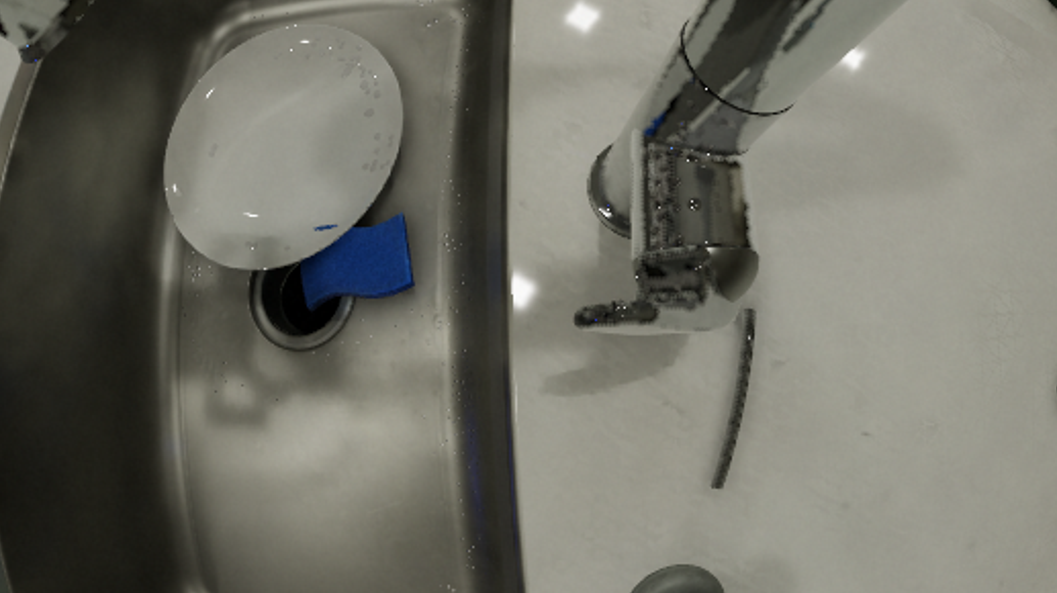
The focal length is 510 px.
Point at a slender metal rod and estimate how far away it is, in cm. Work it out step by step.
Position in the image: (728, 438)
Opposite edges: (719, 488), (753, 309)
Size in the image = √((753 − 719)² + (488 − 309)²) = 182 px
True size ≈ 8.6 cm
Depth = focal length × true size ÷ size in the image = 510 × 8.6 ÷ 182 = 24.1 cm
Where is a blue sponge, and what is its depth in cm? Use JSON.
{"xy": [360, 266], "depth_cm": 41.6}
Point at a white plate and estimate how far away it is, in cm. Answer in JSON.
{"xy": [299, 125], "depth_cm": 42.7}
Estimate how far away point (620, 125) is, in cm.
23.8
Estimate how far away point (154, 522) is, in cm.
33.5
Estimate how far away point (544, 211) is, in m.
0.226
